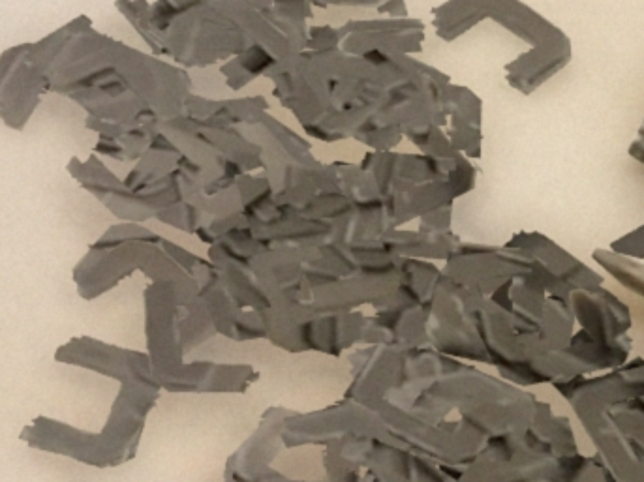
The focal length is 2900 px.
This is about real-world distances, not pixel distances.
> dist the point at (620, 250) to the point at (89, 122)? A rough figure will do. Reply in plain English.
It's about 10 cm.
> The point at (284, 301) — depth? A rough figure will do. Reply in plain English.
Roughly 51 cm.
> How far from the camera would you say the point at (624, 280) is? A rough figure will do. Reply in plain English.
53 cm.
